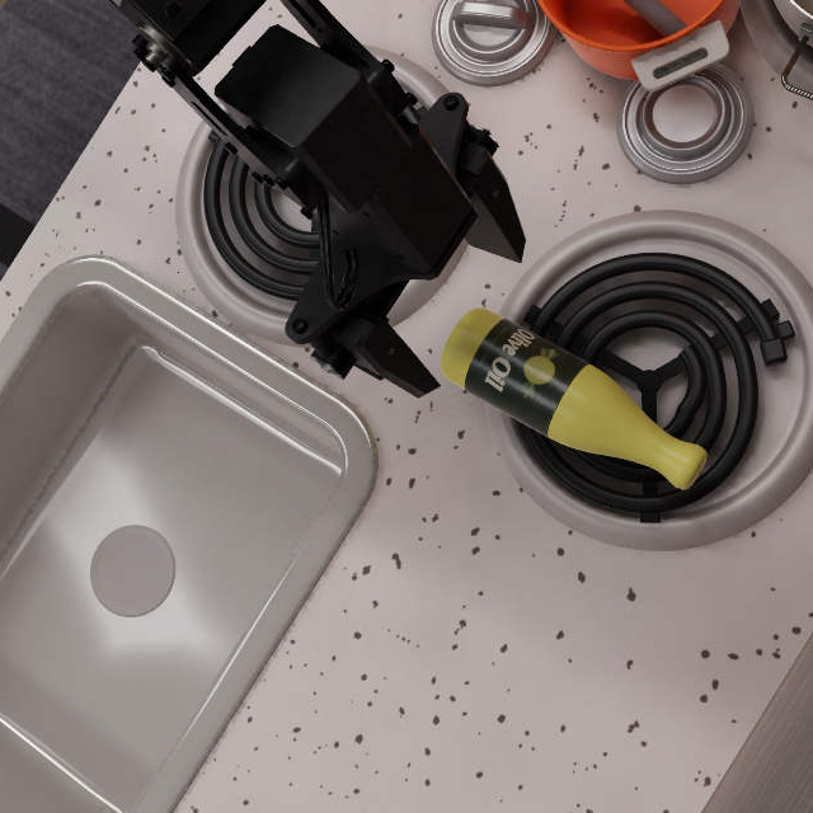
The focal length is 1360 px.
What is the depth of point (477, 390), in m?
0.531
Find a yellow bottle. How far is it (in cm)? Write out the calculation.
Location: (546, 403)
Edges: (451, 333), (698, 474)
Apparent size = √((698 − 451)² + (474 − 333)²) = 284 px
Real size ≈ 10.7 cm
Depth = focal length × real size ÷ apparent size = 1360 × 10.7 ÷ 284 = 51.2 cm
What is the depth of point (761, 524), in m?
0.532
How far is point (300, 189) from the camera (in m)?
0.391
